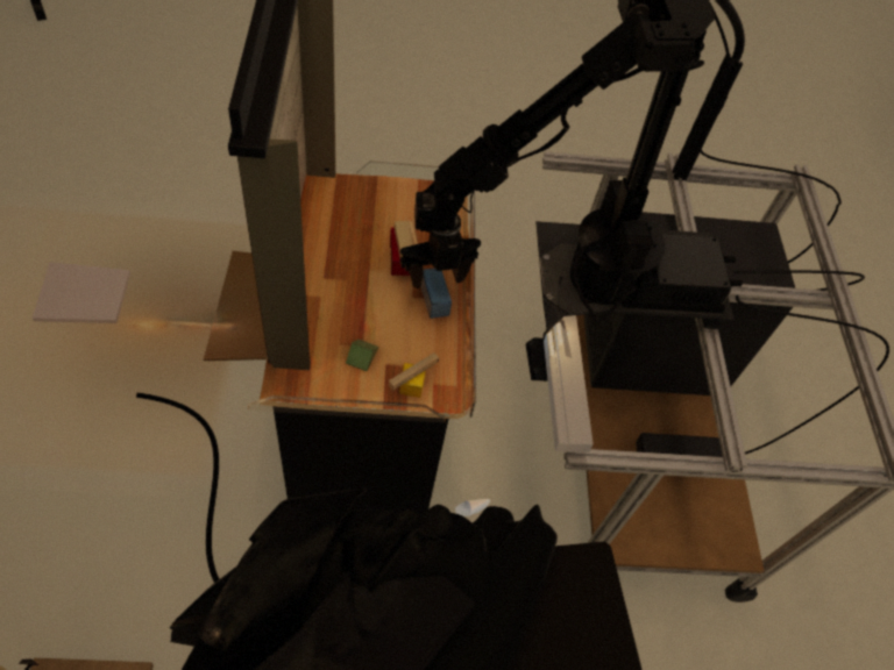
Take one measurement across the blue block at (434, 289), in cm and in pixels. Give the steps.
Physical span ≈ 6.6 cm
Edge pixels: (428, 268), (442, 316)
Apparent span = √((442 - 428)² + (316 - 268)²) = 50 px
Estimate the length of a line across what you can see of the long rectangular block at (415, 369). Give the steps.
Physical span ≈ 7.1 cm
Edge pixels: (389, 386), (437, 356)
Apparent span = √((437 - 389)² + (386 - 356)²) = 57 px
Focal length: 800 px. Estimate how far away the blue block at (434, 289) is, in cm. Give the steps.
Depth = focal length · physical span / apparent span = 800 · 6.6 / 50 = 105.6 cm
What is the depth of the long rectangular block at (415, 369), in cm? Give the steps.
Depth = focal length · physical span / apparent span = 800 · 7.1 / 57 = 99.6 cm
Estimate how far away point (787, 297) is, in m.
1.14
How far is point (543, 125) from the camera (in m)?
0.81
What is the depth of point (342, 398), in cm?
96.0
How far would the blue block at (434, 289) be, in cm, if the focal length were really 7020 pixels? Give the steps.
Depth = focal length · physical span / apparent span = 7020 · 6.6 / 50 = 926.6 cm
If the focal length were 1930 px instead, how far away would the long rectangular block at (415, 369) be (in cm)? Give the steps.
Depth = focal length · physical span / apparent span = 1930 · 7.1 / 57 = 240.4 cm
